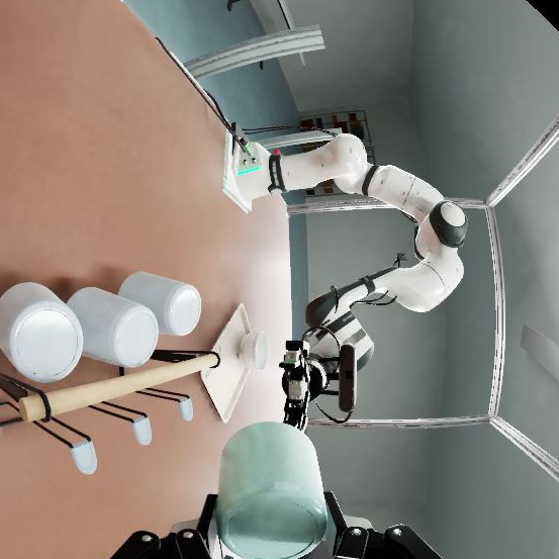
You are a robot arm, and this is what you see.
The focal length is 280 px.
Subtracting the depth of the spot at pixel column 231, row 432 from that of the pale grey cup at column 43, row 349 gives -0.582 m.
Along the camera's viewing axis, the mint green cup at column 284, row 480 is 0.111 m out.
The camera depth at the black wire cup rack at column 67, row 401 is 0.123 m.
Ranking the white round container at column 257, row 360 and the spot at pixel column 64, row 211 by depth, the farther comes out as the white round container at column 257, row 360.
